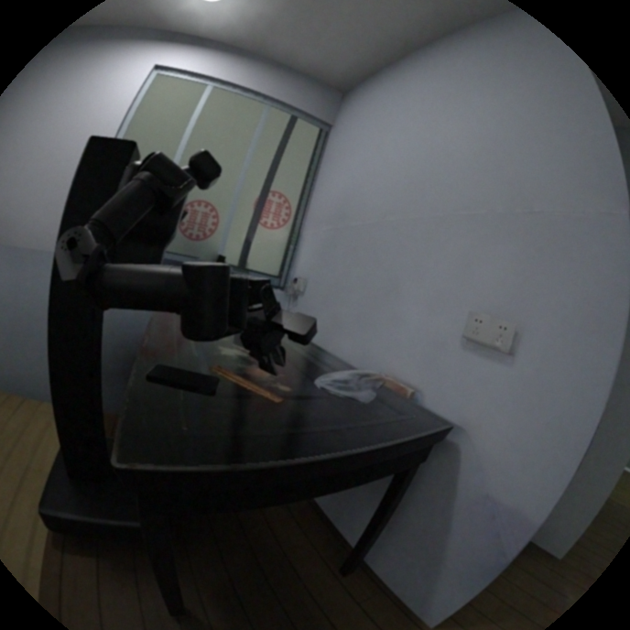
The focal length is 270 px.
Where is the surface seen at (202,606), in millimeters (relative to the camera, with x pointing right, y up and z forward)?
(-384, -1014, 448)

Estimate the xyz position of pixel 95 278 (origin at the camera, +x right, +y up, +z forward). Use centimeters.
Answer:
(-34.4, 6.2, 31.4)

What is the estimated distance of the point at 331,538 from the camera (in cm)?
96.5

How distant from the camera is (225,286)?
0.379 meters

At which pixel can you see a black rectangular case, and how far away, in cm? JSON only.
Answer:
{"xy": [181, 377], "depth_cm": 54.7}

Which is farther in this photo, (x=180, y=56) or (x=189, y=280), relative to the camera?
(x=180, y=56)

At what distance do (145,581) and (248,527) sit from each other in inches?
22.29

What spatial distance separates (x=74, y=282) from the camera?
274mm

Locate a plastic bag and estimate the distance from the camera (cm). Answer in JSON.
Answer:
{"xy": [337, 384], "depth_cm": 78.2}

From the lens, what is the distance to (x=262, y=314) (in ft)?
1.641

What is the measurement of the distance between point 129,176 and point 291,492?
0.884 metres

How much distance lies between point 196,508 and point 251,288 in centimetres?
40.3

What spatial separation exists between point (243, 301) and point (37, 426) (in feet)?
5.825

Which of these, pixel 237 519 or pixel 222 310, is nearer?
pixel 222 310

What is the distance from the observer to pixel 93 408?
2.084 feet

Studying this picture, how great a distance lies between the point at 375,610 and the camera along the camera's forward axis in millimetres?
552

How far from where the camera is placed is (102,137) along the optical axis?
0.493m

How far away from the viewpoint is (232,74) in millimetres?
1308

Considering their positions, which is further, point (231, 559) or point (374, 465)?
point (231, 559)
